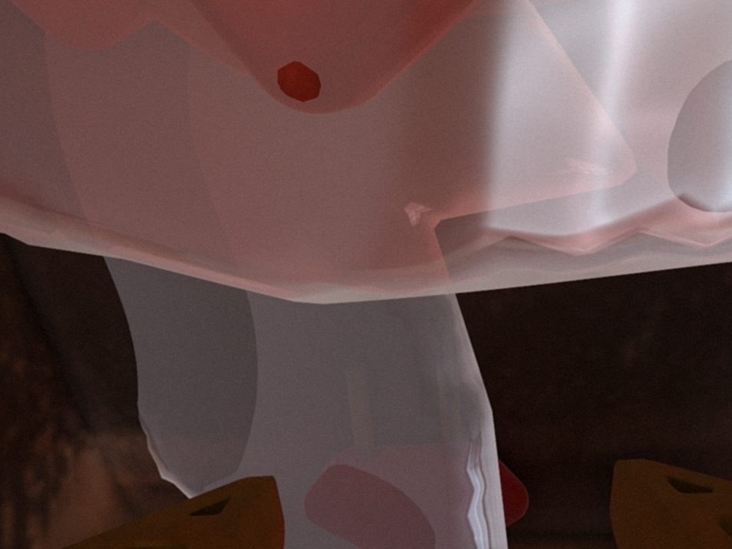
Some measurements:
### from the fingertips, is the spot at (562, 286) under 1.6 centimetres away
no

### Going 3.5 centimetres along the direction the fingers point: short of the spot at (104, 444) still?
no

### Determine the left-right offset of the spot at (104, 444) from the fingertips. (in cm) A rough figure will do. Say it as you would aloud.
seven centimetres left

